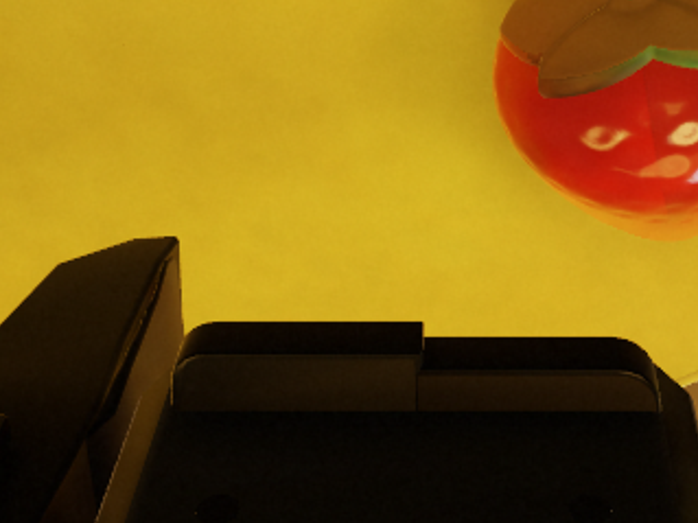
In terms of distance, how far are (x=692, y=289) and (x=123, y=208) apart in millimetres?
94

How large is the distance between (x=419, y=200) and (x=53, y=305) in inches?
4.06

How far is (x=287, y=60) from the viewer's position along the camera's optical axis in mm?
211

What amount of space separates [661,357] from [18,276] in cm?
10.9

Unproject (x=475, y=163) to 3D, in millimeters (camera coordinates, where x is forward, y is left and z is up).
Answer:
(217, -20, 15)

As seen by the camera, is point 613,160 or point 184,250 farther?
point 184,250

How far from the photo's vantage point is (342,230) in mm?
226

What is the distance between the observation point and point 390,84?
21.1 centimetres

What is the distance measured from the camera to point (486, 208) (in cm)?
22.1

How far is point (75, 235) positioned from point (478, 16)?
0.08m

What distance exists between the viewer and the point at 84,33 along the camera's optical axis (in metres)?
0.21

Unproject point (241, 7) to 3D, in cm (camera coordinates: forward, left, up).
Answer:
(20.8, 1.6, 3.8)

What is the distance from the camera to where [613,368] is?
2.58 inches

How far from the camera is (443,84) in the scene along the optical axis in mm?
210

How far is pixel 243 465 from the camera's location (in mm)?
65
